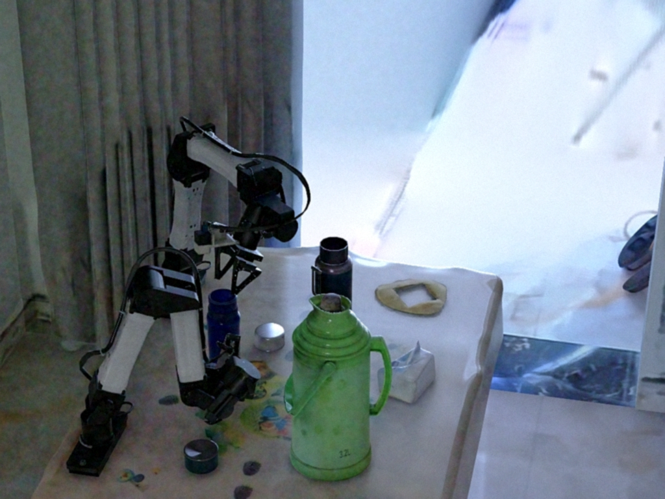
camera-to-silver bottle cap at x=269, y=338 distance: 3.65m
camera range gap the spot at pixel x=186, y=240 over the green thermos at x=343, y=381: 0.56m
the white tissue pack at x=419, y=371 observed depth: 3.49m
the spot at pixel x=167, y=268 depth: 3.78m
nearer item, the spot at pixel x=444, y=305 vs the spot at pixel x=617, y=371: The spot at pixel x=444, y=305
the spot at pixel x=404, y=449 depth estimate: 3.35m
